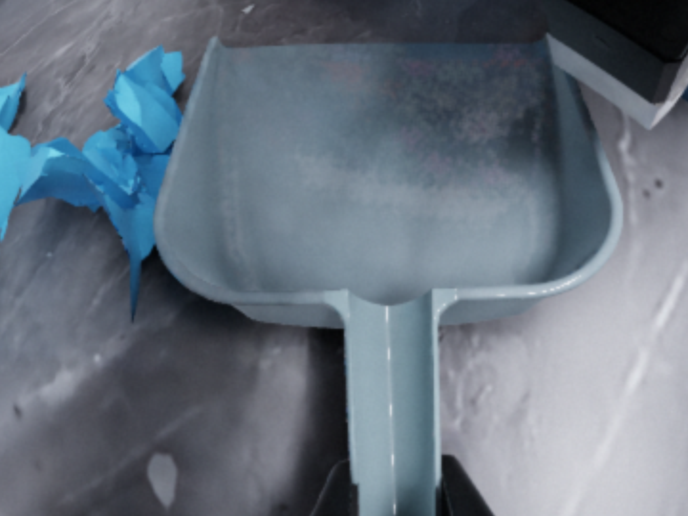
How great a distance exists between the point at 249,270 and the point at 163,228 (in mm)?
29

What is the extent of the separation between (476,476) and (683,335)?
7.2 centimetres

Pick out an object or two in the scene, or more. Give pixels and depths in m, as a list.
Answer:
- grey dustpan [348,236]: 0.138 m

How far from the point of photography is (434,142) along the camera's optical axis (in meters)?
0.149

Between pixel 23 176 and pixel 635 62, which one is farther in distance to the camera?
pixel 23 176

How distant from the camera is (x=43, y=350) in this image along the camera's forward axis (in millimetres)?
132

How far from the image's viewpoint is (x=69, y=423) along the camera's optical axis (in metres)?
0.122

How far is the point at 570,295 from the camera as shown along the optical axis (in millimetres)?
127

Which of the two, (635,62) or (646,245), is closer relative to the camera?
(635,62)

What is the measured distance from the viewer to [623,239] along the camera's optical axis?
0.132 metres

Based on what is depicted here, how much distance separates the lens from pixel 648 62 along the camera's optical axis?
65mm

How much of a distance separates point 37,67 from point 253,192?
14.0 cm

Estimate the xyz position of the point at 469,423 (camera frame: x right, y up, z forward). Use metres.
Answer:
(0.030, -0.042, 0.116)

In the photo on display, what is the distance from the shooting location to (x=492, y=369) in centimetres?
12.1

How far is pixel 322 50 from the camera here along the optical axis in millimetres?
171

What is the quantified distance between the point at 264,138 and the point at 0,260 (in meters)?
0.104

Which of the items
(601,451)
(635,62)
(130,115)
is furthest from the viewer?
(130,115)

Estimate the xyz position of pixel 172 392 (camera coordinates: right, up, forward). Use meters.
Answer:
(-0.046, -0.036, 0.125)
